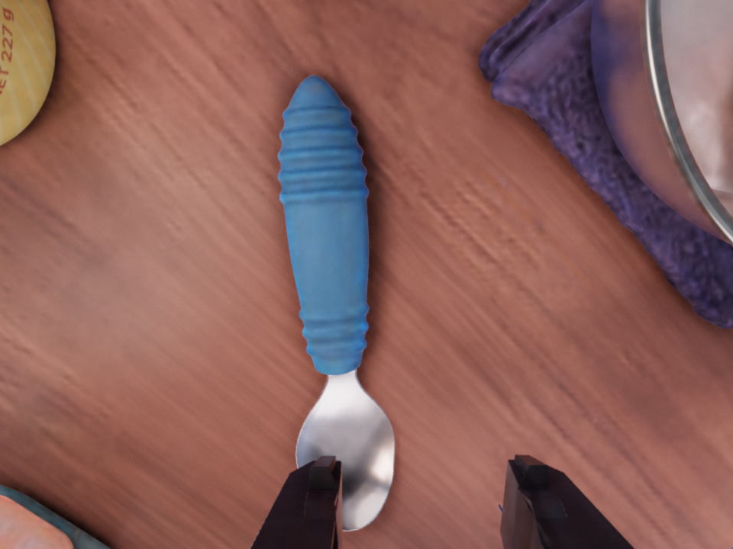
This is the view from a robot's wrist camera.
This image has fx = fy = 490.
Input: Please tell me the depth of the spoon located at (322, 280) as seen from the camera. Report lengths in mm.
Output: 129 mm
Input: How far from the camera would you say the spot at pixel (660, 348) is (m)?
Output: 0.152 m
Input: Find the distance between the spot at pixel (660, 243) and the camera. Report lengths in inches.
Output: 5.1 in
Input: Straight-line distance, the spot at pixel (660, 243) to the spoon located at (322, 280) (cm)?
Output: 9.1 cm
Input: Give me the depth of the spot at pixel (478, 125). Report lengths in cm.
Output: 13.6 cm
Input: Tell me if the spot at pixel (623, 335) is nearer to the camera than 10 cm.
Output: no
